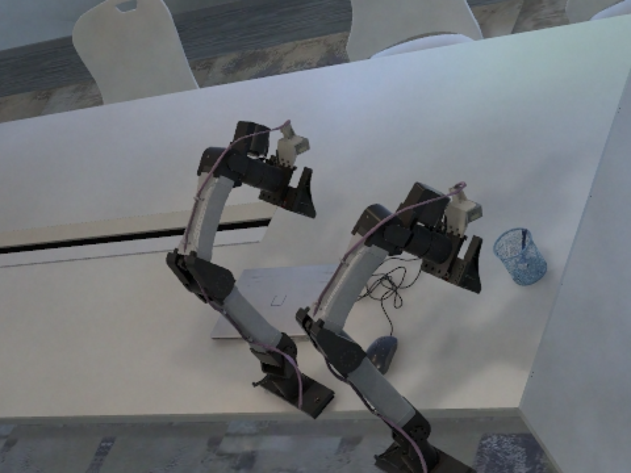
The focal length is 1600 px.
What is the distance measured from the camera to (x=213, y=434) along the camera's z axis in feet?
17.46

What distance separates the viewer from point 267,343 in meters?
3.46

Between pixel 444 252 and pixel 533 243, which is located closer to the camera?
pixel 444 252

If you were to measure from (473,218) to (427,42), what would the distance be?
2.04m

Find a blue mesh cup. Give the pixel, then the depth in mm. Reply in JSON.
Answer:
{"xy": [535, 263], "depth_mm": 3490}

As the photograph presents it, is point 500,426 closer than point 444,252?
No

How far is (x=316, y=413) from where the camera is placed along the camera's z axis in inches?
137.23

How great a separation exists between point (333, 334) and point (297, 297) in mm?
866

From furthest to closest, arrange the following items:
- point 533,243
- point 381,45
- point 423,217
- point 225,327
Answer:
point 381,45 > point 225,327 > point 533,243 > point 423,217

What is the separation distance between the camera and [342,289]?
292.4 centimetres

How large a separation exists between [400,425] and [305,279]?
789 millimetres

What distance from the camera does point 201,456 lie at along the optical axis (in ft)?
17.30

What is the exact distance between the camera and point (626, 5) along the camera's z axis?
4.58 metres

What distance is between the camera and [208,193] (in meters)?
3.31

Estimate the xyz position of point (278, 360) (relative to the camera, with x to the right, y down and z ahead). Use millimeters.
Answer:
(-81, 270, 3478)

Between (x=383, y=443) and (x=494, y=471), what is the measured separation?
433mm

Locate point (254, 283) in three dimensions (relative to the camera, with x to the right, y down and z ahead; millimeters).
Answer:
(-149, 114, 3917)

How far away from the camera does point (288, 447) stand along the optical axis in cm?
509.5
